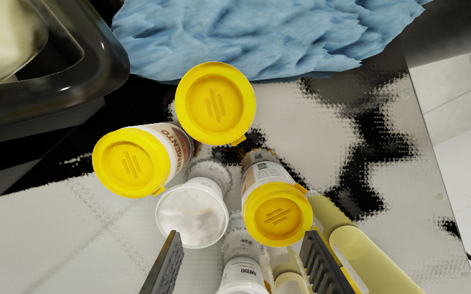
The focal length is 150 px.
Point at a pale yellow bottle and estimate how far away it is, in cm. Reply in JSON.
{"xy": [376, 280], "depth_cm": 12.6}
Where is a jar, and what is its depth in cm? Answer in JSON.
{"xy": [265, 170], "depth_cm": 13.7}
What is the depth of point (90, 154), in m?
0.17
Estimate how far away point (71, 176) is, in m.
0.18
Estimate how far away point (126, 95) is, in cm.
15.4
